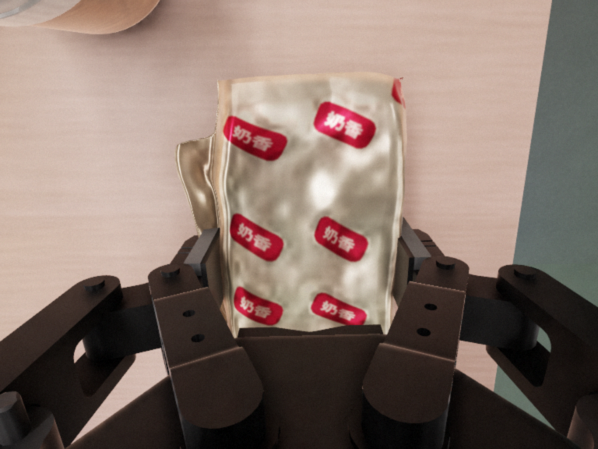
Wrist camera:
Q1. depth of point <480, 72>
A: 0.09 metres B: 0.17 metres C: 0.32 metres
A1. B

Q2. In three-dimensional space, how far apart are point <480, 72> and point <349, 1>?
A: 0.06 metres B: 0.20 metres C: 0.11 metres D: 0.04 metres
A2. A

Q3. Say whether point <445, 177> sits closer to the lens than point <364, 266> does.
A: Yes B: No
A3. B

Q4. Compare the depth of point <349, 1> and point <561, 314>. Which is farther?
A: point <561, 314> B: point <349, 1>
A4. B

